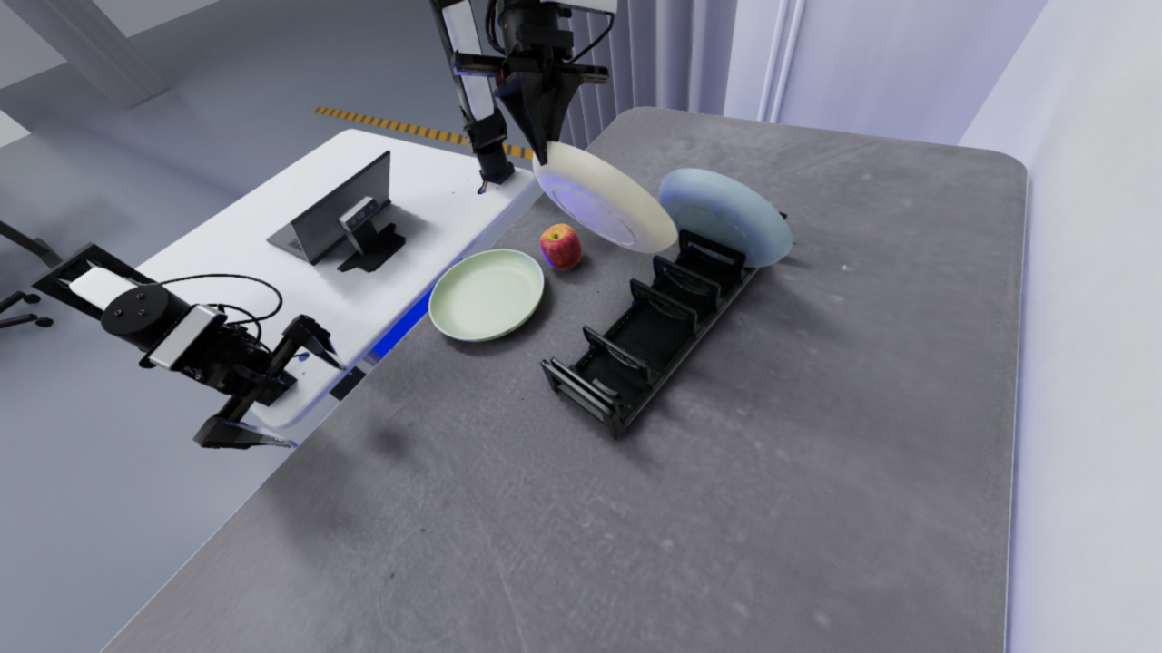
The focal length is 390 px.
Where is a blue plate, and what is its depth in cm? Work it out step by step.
Location: (687, 196)
Edge pixels: (660, 184), (790, 248)
Size in the image = √((790 - 660)² + (248 - 184)²) = 145 px
Physical size ≈ 18.5 cm
Depth = focal length · physical size / size in the image = 390 · 18.5 / 145 = 49.8 cm
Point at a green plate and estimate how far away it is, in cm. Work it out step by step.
Location: (502, 290)
Edge pixels: (433, 322), (540, 268)
Size in the image = √((540 - 433)² + (322 - 268)²) = 120 px
Physical size ≈ 19.5 cm
Depth = focal length · physical size / size in the image = 390 · 19.5 / 120 = 63.4 cm
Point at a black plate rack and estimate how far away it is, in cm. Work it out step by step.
Location: (676, 312)
Edge pixels: (577, 403), (712, 240)
Size in the image = √((712 - 577)² + (403 - 240)²) = 212 px
Physical size ≈ 30.3 cm
Depth = focal length · physical size / size in the image = 390 · 30.3 / 212 = 55.7 cm
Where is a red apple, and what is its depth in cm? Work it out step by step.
Location: (565, 254)
Edge pixels: (551, 226), (571, 267)
Size in the image = √((571 - 551)² + (267 - 226)²) = 46 px
Physical size ≈ 7.5 cm
Depth = focal length · physical size / size in the image = 390 · 7.5 / 46 = 63.6 cm
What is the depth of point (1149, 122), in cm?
43.1
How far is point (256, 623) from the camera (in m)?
0.433
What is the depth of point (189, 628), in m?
0.441
